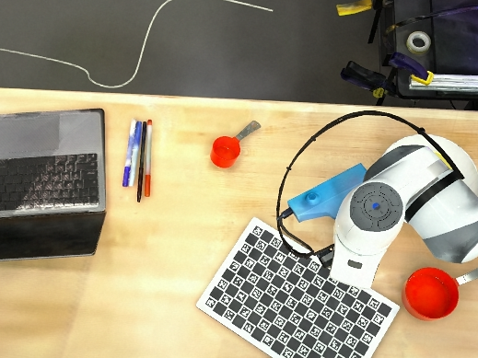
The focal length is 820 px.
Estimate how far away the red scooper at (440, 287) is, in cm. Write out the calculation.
True size ≈ 8.9 cm
Edge pixels: (440, 269), (440, 318)
Apparent size = 318 - 269 = 49 px
Distance from the camera = focal length × true size / apparent size = 820 × 8.9 / 49 = 148.9 cm
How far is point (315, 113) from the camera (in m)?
1.590
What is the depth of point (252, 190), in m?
1.554
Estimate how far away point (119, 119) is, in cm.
163.3
